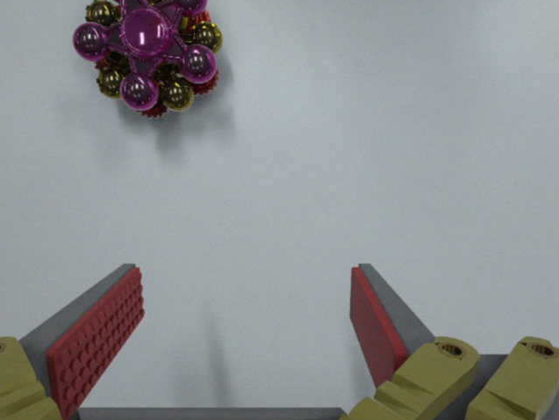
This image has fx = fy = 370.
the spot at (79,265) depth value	0.24 metres
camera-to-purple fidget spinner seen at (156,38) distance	0.19 metres
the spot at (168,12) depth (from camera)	0.19 metres
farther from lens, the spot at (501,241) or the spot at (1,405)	The spot at (501,241)
